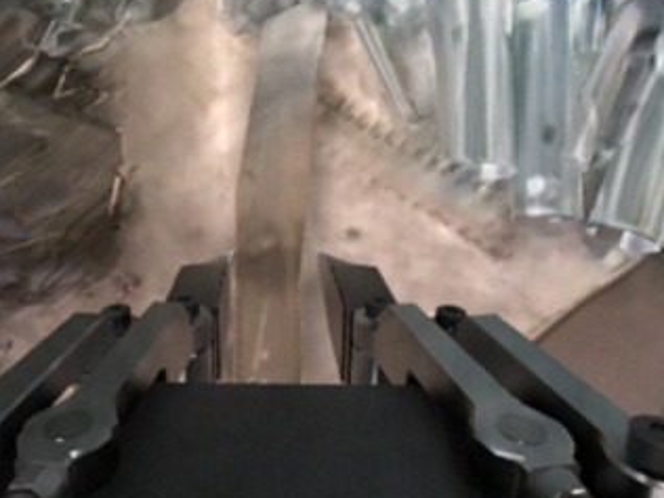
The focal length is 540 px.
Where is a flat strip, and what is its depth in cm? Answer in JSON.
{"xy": [286, 87], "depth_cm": 18.3}
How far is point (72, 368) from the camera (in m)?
0.080
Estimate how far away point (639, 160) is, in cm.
16.7
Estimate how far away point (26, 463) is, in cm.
5.7
